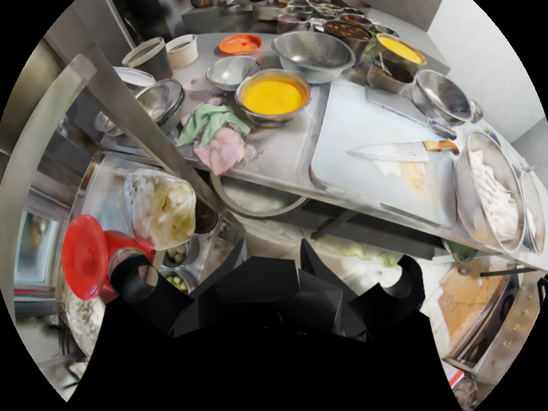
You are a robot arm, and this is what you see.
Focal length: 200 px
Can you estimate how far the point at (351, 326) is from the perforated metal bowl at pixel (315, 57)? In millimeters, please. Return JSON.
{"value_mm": 708}
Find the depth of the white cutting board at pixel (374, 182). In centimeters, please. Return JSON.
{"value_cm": 36.8}
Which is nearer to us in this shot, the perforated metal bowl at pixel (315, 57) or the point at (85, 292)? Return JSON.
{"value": "point at (85, 292)"}
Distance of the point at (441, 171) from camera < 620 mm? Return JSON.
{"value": true}
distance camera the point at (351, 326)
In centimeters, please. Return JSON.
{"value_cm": 6.3}
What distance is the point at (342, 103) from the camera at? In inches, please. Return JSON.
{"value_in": 17.0}
